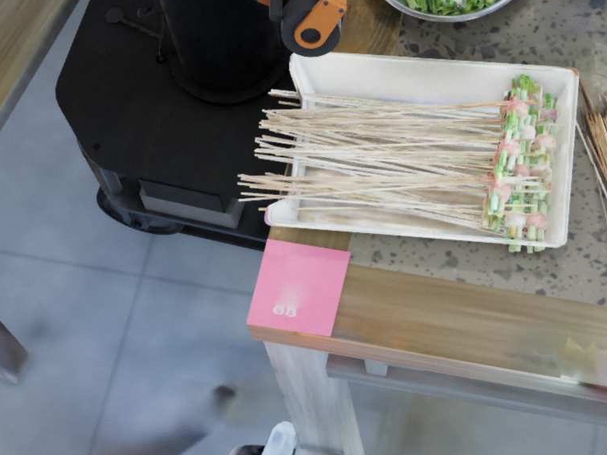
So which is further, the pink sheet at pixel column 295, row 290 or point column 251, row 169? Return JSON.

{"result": "point column 251, row 169"}

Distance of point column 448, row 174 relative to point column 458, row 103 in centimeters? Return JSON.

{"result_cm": 9}

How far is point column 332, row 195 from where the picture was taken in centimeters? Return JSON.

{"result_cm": 191}

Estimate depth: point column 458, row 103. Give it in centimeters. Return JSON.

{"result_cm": 194}

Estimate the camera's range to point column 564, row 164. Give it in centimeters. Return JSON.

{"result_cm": 187}

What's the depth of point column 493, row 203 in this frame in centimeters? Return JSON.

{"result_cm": 182}

